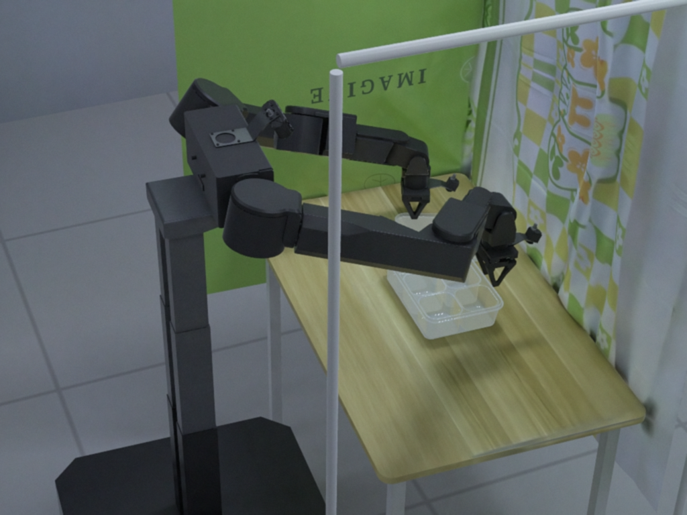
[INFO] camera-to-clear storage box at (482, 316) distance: 10.1 ft
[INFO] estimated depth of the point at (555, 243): 10.4 ft
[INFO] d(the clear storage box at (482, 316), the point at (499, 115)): 1.9 ft
